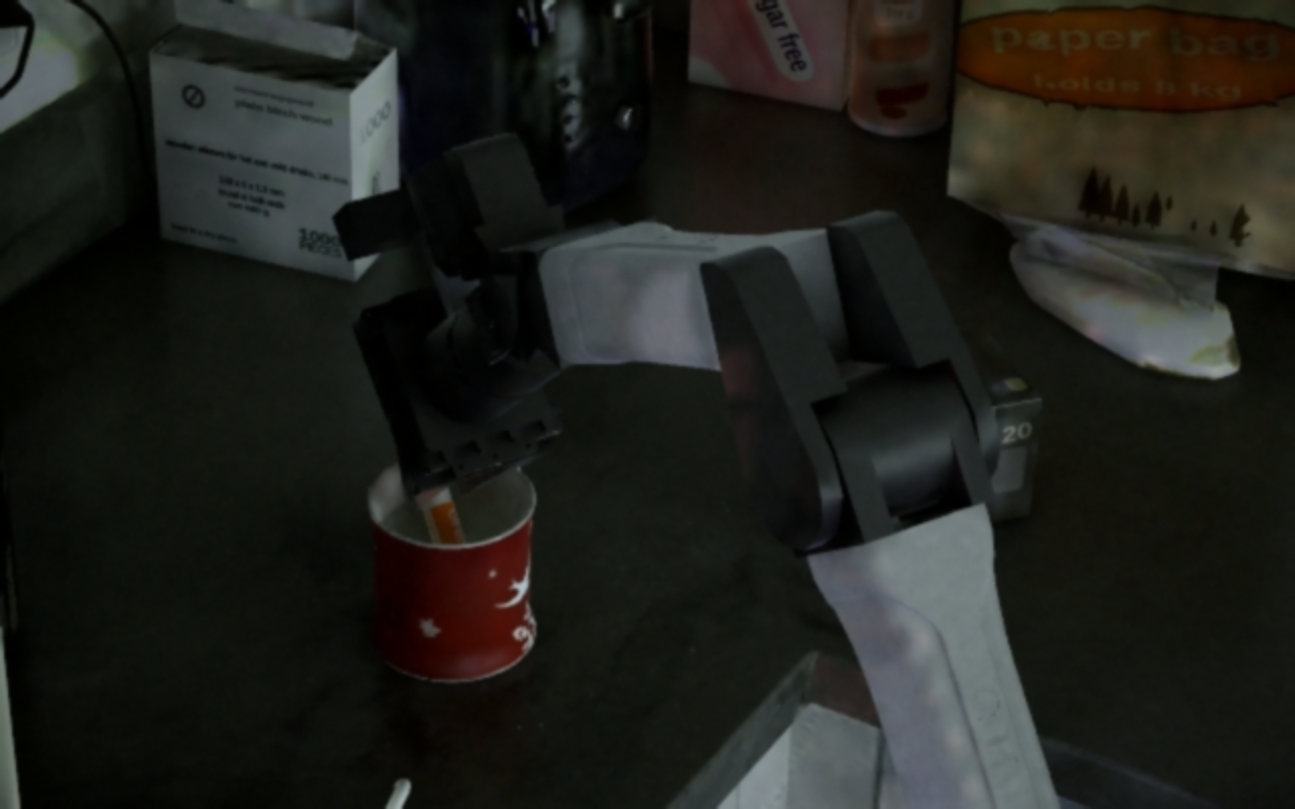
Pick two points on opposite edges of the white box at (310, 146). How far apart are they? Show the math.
True size: about 16.3 cm
Endpoints: (154, 112), (398, 165)
Apparent size = sqrt((398 - 154)^2 + (165 - 112)^2) = 250 px
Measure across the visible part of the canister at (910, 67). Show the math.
True size: about 6.8 cm
Endpoints: (852, 63), (948, 70)
Apparent size = sqrt((948 - 852)^2 + (70 - 63)^2) = 96 px
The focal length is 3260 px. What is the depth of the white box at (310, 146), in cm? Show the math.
Depth = focal length * true size / apparent size = 3260 * 16.3 / 250 = 212.6 cm
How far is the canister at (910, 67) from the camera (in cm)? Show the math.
Depth = focal length * true size / apparent size = 3260 * 6.8 / 96 = 230.9 cm
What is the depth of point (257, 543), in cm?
189.8
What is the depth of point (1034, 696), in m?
1.794
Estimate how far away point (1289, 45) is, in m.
2.006
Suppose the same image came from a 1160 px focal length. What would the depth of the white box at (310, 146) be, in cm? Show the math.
Depth = focal length * true size / apparent size = 1160 * 16.3 / 250 = 75.6 cm
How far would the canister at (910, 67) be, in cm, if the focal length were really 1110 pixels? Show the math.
Depth = focal length * true size / apparent size = 1110 * 6.8 / 96 = 78.6 cm
